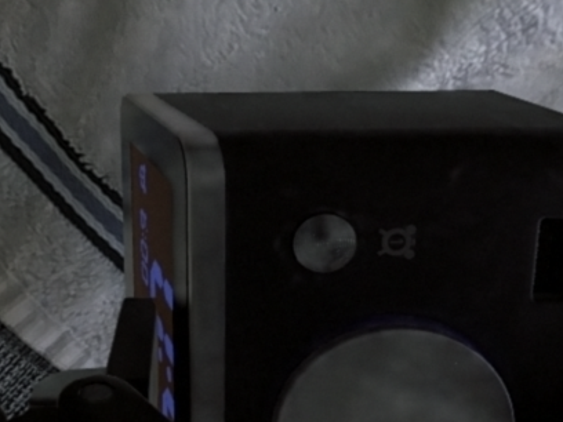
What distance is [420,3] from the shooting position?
21.4 centimetres

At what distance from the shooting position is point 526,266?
0.426ft

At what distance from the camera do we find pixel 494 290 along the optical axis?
0.130m

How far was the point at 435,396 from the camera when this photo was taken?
0.131 meters

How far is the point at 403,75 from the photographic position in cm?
21.7

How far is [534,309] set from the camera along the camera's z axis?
5.20 inches

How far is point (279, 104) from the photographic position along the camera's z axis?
0.503 feet

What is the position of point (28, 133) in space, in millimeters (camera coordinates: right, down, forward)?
(-74, -23, 217)

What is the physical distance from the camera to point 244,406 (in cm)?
13.1

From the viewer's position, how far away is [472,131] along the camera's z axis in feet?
0.421
